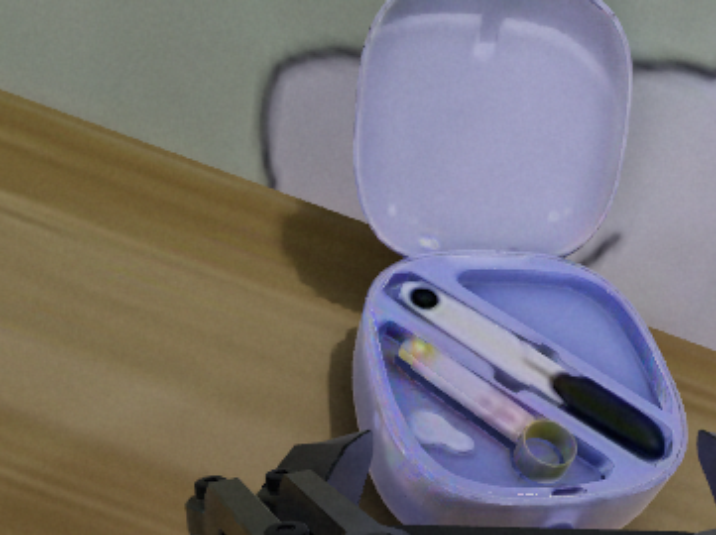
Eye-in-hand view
sensor-to-short hollow cylinder distance - 30 cm
width (the short hollow cylinder) - 2 cm
